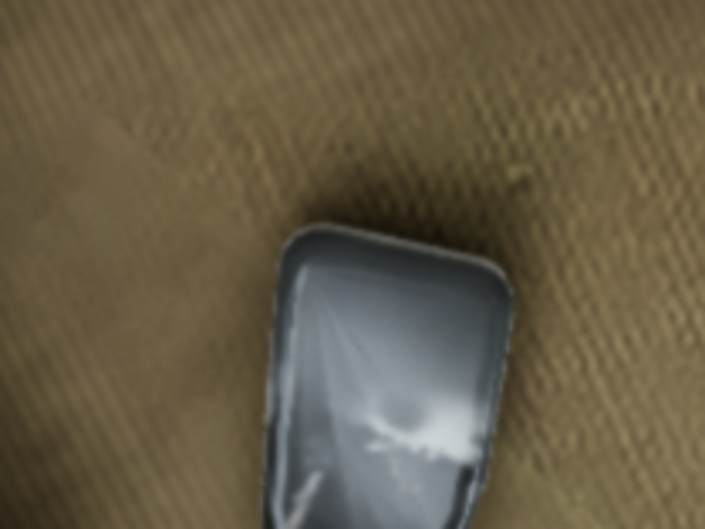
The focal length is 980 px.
How distant is the surface at column 301, row 38 from the surface at column 369, row 456? Use a full sentence.
In the real scene, the surface at column 369, row 456 and the surface at column 301, row 38 are separated by 90 mm, point to point.

What depth does the camera see the surface at column 656, row 352 at? Use a full sentence.
The distance between the lens and the surface at column 656, row 352 is 215 mm.

Distance from the surface at column 463, row 1 to the surface at column 656, row 352? Use a full sentence.
The distance separating the surface at column 656, row 352 and the surface at column 463, row 1 is roughly 87 mm.

Quick one: depth of the surface at column 301, row 38? Use a full sentence.
The surface at column 301, row 38 has a depth from the camera of 211 mm.

What is the direct line distance between the surface at column 123, row 274 and the surface at column 534, row 146? Use a full sentence.
The actual distance between the surface at column 123, row 274 and the surface at column 534, row 146 is close to 94 mm.

